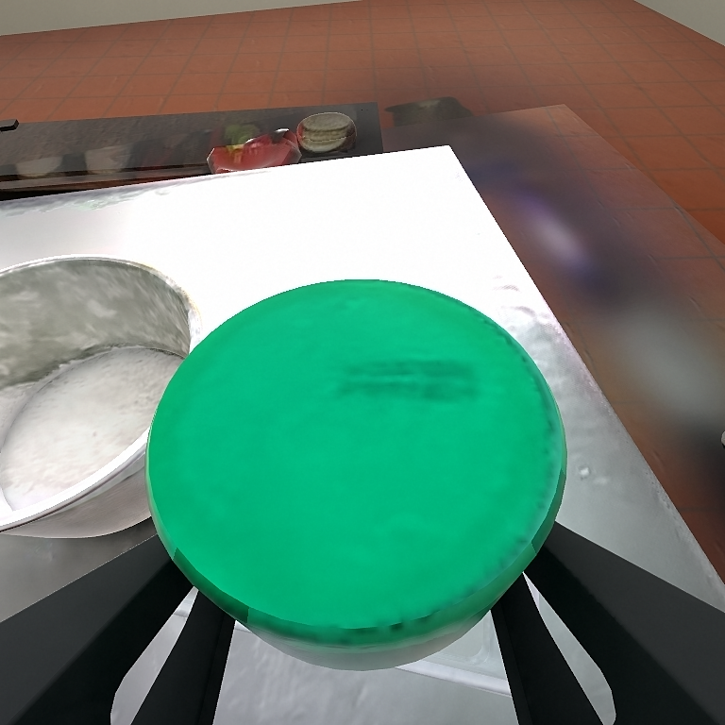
How far does the camera sit from the spot at (717,387)? A rough figure will do. Answer: 48 inches
How much deeper does the spot at (671,400) sit in the image than the spot at (77,576)? A rough figure will do. Answer: 36 inches
Report the point-to-point distance between the spot at (671,400) and the spot at (269,457). A rough figure will do. Answer: 57 inches
Is the spot at (612,364) less than 100 inches out from the lens? True or false? Answer: True
The spot at (269,457) — depth? A rough figure will do. Answer: 2 inches
What's the camera depth reading for the spot at (709,337)? A rough figure will do. Answer: 52 inches
How far from the camera would you say the spot at (20,304) is? A rough figure will do. Answer: 11 inches
